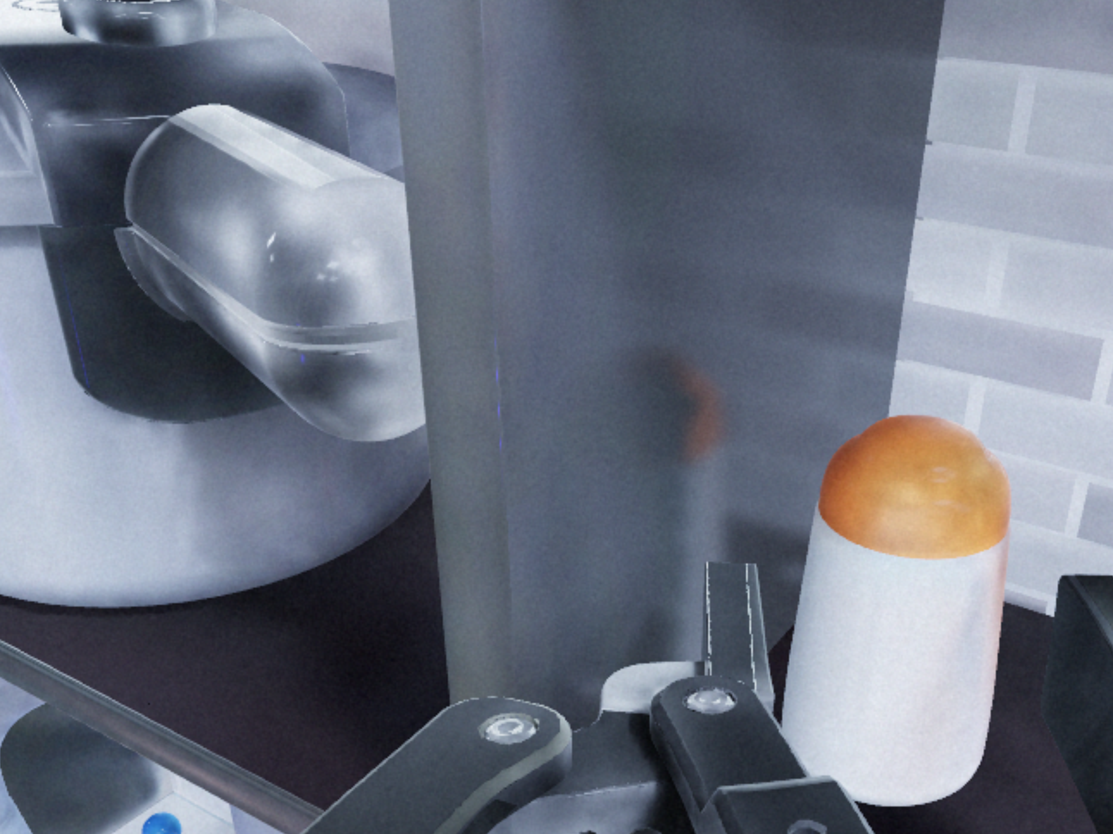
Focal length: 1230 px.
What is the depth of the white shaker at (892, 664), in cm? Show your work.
Real size ≈ 6.2 cm
Endpoints: (872, 804), (928, 415)
Size in pixels = √((928 - 872)² + (804 - 415)²) = 393 px
Distance from the camera = focal length × real size / size in pixels = 1230 × 6.2 / 393 = 19.4 cm
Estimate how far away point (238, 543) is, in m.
0.238
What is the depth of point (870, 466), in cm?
17.9
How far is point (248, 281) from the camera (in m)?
0.156
